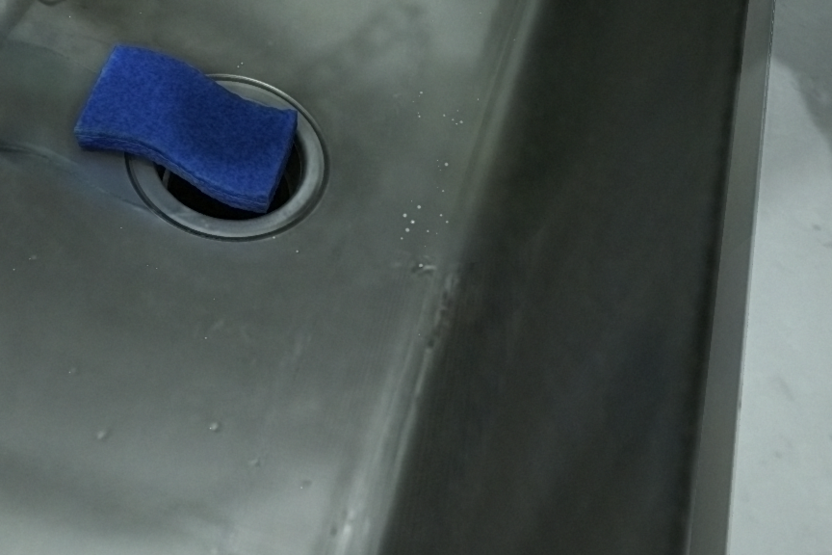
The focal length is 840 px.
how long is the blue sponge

11.5 centimeters

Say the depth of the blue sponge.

49.1 centimeters

